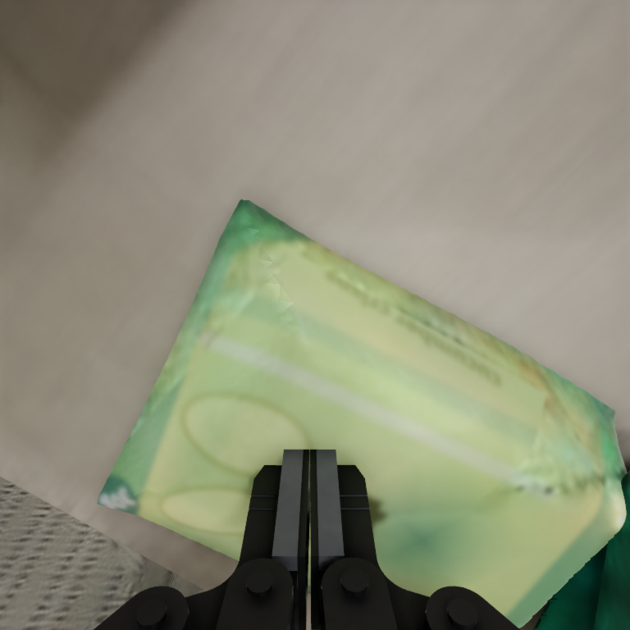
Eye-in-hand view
Give me the range from the camera to the point at x=94, y=618.
(1) 0.249 m
(2) 0.923 m
(3) 1.777 m
(4) 0.480 m
Answer: 4
The point at x=484, y=488 — depth?
(1) 0.133 m
(2) 0.080 m
(3) 0.048 m
(4) 0.028 m
Answer: 1
Depth to the point at x=612, y=148, please.
(1) 0.044 m
(2) 0.123 m
(3) 0.206 m
(4) 0.074 m
Answer: 2
What's the camera depth reading for the point at x=392, y=399?
(1) 0.083 m
(2) 0.122 m
Answer: 2
distance the point at x=392, y=399 and the point at x=305, y=114
(1) 0.072 m
(2) 0.024 m
(3) 0.042 m
Answer: 1
Is the point at x=510, y=482 less than 0.3 m from the camera?
(1) Yes
(2) No
Answer: 1
I want to know how far the point at x=305, y=114 is from the camera.
(1) 0.209 m
(2) 0.120 m
(3) 0.069 m
(4) 0.363 m
Answer: 2
How far from the camera would you say the point at x=513, y=148 is?
(1) 0.123 m
(2) 0.181 m
(3) 0.393 m
(4) 0.267 m
Answer: 1
